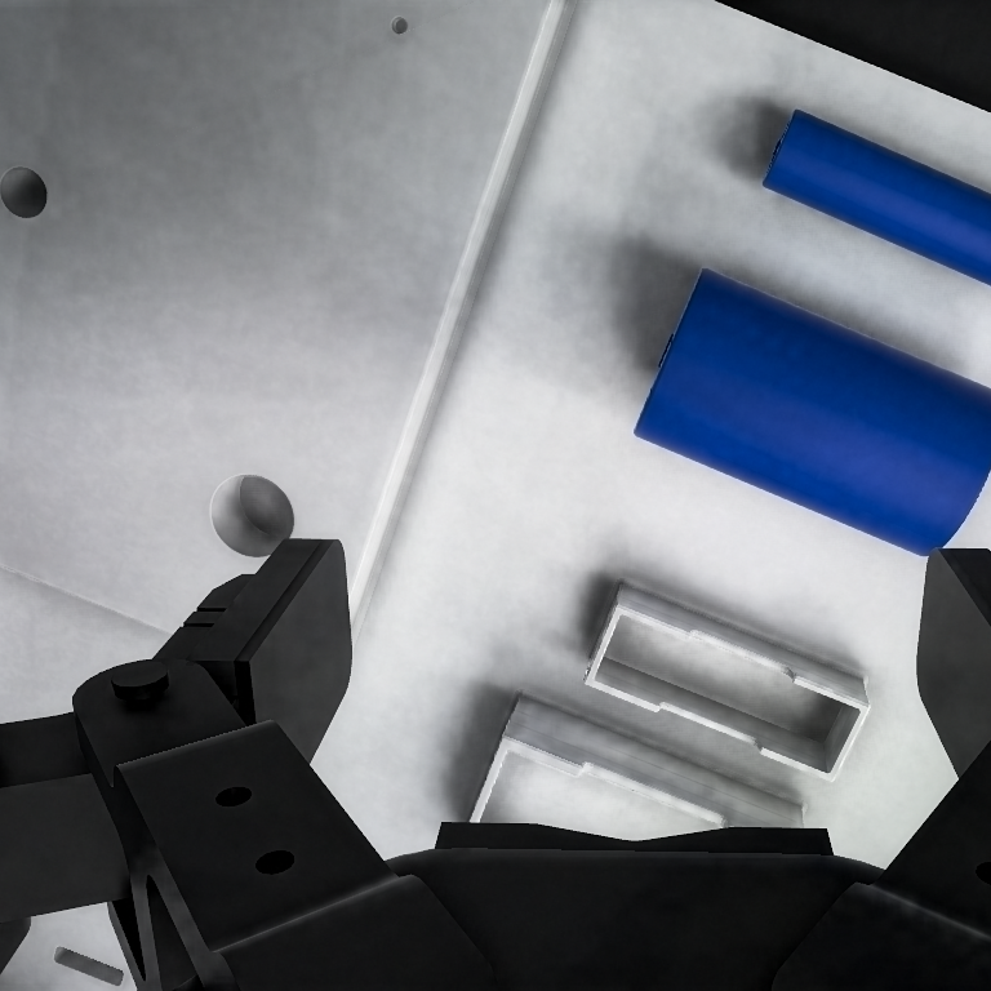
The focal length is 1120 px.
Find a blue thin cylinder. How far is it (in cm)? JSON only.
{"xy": [827, 176], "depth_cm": 19.5}
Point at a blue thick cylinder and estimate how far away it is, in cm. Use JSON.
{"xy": [745, 370], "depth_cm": 18.7}
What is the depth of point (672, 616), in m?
0.226
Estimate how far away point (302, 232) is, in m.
0.207
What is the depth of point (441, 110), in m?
0.199
